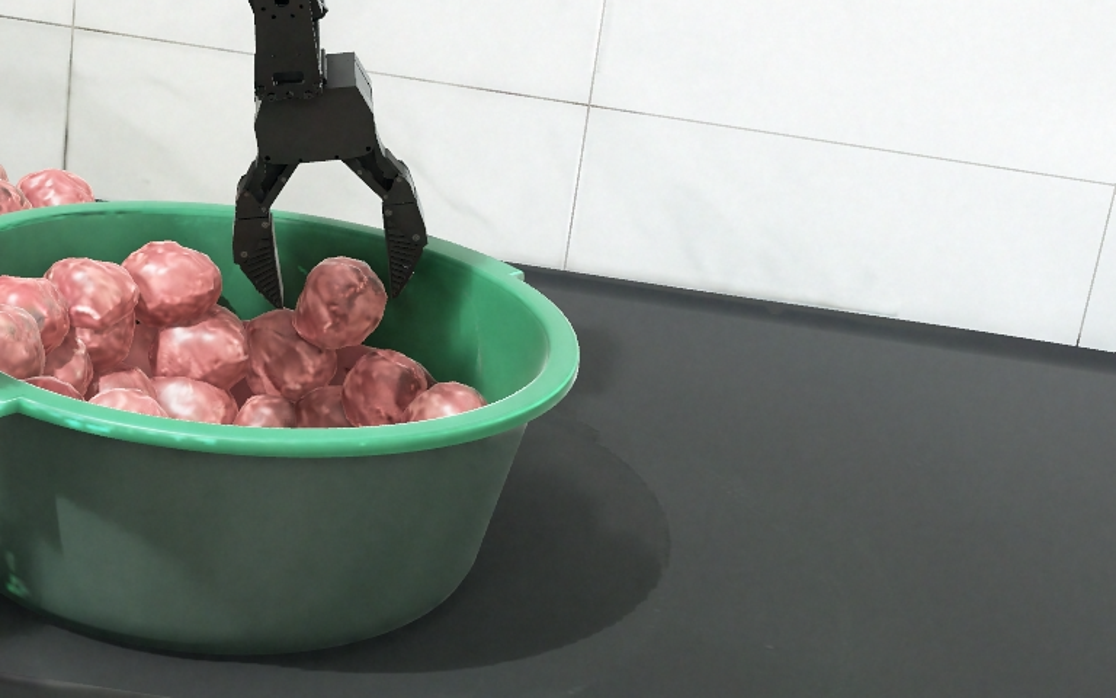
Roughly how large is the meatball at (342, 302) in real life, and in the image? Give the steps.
Physical size ≈ 6.9 cm
Endpoints: (324, 348), (359, 260)
Size in the image = √((359 − 324)² + (348 − 260)²) = 95 px
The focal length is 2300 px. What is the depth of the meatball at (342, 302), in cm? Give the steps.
Depth = focal length × physical size / size in the image = 2300 × 6.9 / 95 = 167.1 cm
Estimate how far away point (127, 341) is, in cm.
160.6
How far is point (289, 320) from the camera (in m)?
1.65
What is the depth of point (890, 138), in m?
2.02
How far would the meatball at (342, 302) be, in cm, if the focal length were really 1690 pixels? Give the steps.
Depth = focal length × physical size / size in the image = 1690 × 6.9 / 95 = 122.7 cm
